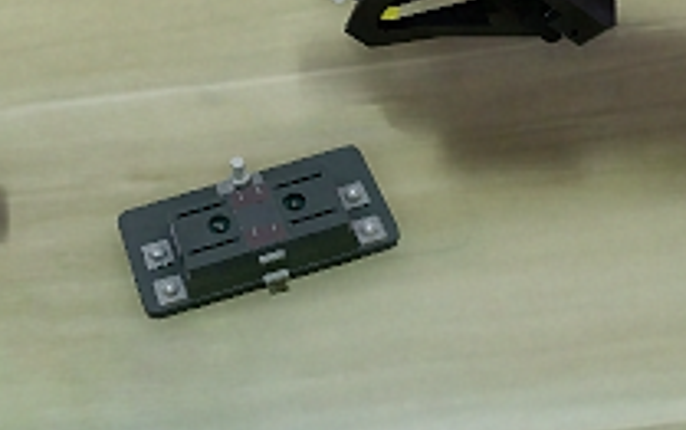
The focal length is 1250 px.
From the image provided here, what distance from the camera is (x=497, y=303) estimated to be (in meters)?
0.461

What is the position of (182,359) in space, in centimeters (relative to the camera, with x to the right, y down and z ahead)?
(-5.7, 5.2, 44.7)

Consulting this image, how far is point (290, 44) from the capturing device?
0.534m

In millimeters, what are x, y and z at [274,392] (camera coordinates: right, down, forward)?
(-24, 61, 440)

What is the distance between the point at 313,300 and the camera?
461 millimetres

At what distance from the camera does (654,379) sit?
44.4cm

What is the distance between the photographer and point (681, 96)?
516 millimetres

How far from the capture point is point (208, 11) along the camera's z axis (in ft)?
1.791

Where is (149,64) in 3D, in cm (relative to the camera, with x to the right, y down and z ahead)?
(-8.3, -6.5, 52.8)

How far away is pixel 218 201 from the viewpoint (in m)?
0.463

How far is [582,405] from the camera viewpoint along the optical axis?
1.439 ft

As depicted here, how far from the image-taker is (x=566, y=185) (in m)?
0.491
